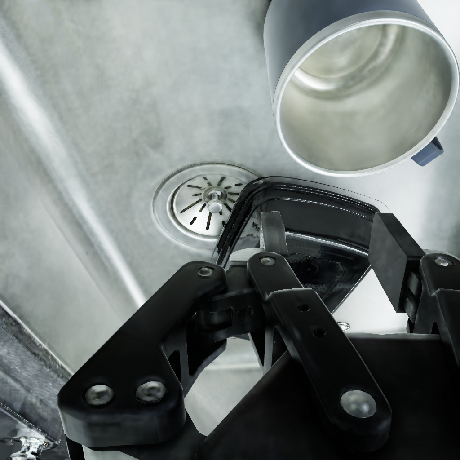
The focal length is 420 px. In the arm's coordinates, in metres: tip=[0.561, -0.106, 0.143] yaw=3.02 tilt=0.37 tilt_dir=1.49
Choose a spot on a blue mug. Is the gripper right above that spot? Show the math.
Blue mug: pixel (347, 96)
Where the gripper would land: (288, 59)
Error right in the image ~ 0.042 m
Error up in the image ~ -0.022 m
Image right, in the arm's axes = (cos(yaw), sin(yaw)) = (cos(3.02), sin(3.02)) = (-0.993, 0.121)
Image up, in the arm's axes = (-sin(yaw), cos(yaw)) = (-0.121, -0.993)
Move = error right * image right + error up * image up = 0.042 * (-0.993, 0.121) + (-0.022) * (-0.121, -0.993) = (-0.039, 0.027) m
Goal = tip + move = (0.561, -0.106) + (-0.039, 0.027) = (0.522, -0.079) m
Length of the move = sqrt((-0.039)**2 + 0.027**2) = 0.047 m
Lined up (within 0.02 m)? 0.047 >= 0.02, so no
